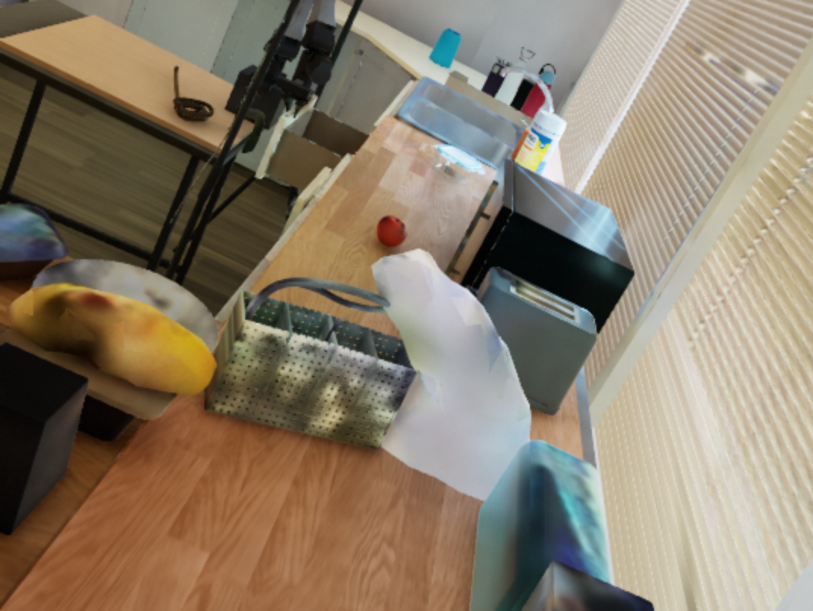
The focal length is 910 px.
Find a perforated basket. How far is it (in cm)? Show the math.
Position in the image: (345, 381)
Endpoints: (221, 335), (413, 379)
Apparent span = sqrt((413 - 221)**2 + (379 - 335)**2) = 197 px
Physical span ~ 26.2 cm
Distance = focal length * physical span / apparent span = 910 * 26.2 / 197 = 121.0 cm
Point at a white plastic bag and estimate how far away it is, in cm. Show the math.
Position in the image: (447, 326)
Endpoints: (448, 277), (458, 490)
Apparent span = sqrt((458 - 448)**2 + (490 - 277)**2) = 213 px
Physical span ~ 30.6 cm
Distance = focal length * physical span / apparent span = 910 * 30.6 / 213 = 130.7 cm
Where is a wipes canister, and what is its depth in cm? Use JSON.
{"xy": [551, 134], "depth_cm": 308.9}
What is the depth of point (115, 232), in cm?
339.3
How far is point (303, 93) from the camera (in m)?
2.48
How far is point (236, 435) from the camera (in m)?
1.17
